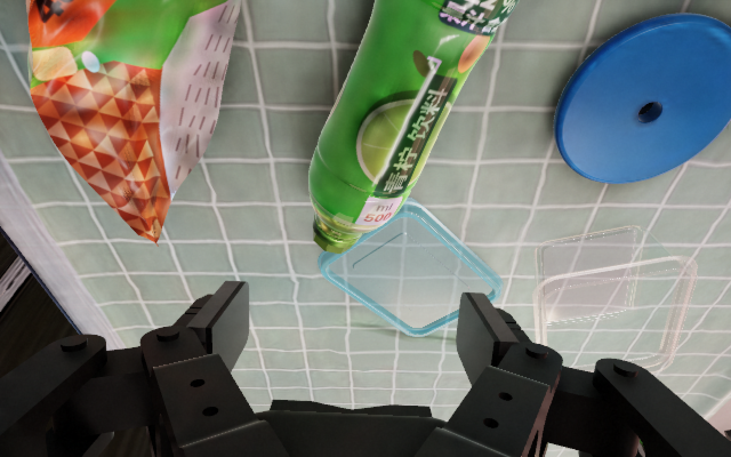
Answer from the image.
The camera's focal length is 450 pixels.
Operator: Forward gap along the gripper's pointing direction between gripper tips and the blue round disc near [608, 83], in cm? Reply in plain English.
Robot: Along where the gripper points, the separation between its tips and the blue round disc is 12.8 centimetres.
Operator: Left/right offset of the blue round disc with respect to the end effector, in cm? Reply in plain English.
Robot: Measured left/right from the fingertips, the blue round disc sits 14.6 centimetres to the right.
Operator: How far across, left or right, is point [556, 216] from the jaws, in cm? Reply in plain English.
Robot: The TCP must translate sideways to align with point [556, 216], by 15.1 centimetres to the right.
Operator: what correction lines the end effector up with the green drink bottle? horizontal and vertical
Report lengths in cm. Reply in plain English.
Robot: Getting the TCP in line with the green drink bottle takes 1.7 centimetres to the right and 7.5 centimetres up.
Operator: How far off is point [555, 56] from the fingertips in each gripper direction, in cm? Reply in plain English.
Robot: Reaching point [555, 56] means the fingers travel 11.6 centimetres to the right, 10.0 centimetres up and 13.5 centimetres forward.
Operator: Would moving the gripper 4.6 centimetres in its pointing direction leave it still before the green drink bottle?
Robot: yes
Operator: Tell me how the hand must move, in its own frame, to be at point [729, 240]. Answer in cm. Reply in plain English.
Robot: The hand-frame displacement from the fingertips to point [729, 240] is 29.5 centimetres to the right, 2.9 centimetres down and 19.9 centimetres forward.
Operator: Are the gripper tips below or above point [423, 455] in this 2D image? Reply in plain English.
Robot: In the 2D image, the gripper tips are above point [423, 455].
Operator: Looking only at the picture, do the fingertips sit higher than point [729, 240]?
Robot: No.
